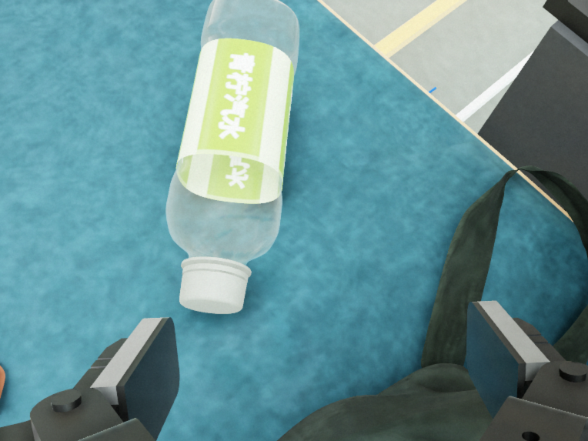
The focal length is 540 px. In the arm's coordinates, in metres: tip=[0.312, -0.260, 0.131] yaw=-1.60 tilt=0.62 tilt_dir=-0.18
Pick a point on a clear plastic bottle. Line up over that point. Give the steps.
Clear plastic bottle: pixel (249, 160)
Where the gripper would land: (297, 384)
Error right in the picture ≈ -0.023 m
Error up in the picture ≈ 0.099 m
Picture right, in the arm's axes = (cos(yaw), sin(yaw)) = (cos(-1.60), sin(-1.60)) = (-0.029, -1.000)
Picture up, in the arm's axes = (-sin(yaw), cos(yaw)) = (1.000, -0.029)
Move = error right * picture right + error up * picture up = -0.023 * (-0.029, -1.000) + 0.099 * (1.000, -0.029) = (0.100, 0.020) m
New position = tip + move = (0.312, -0.260) + (0.100, 0.020) = (0.412, -0.240) m
Length of the move = sqrt(0.100^2 + 0.020^2) = 0.102 m
Lined up before moving (within 0.02 m)? 0.102 >= 0.02, so no
